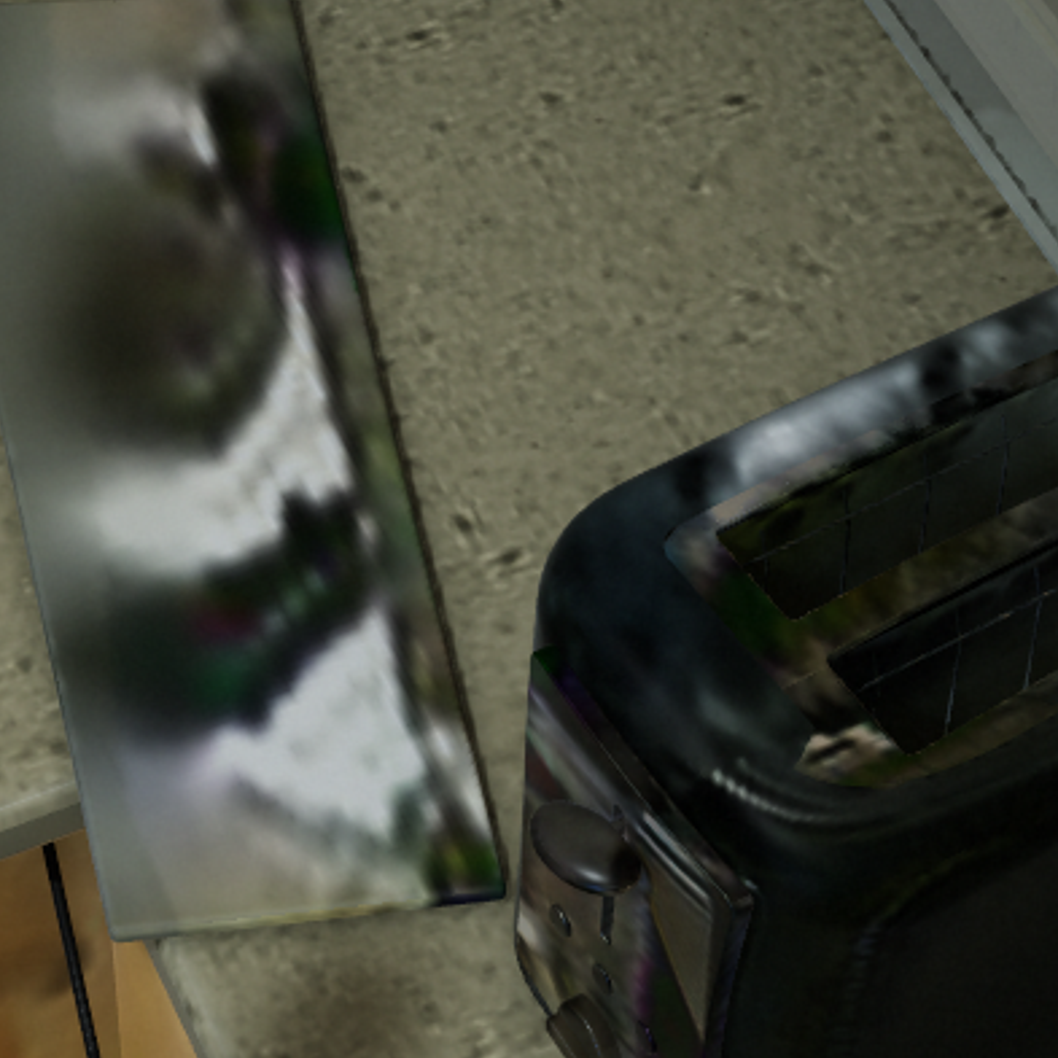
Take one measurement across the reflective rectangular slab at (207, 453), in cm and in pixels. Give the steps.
True size ≈ 12.7 cm
Endpoints: (16, 495), (389, 415)
Apparent size = √((389 − 16)² + (495 − 415)²) = 381 px
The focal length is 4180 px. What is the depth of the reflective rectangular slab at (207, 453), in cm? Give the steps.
Distance = focal length × true size ÷ apparent size = 4180 × 12.7 ÷ 381 = 139.3 cm
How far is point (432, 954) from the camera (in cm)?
127.8
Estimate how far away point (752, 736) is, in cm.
109.6
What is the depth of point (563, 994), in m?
1.233
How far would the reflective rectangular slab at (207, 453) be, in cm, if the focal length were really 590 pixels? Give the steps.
Distance = focal length × true size ÷ apparent size = 590 × 12.7 ÷ 381 = 19.7 cm
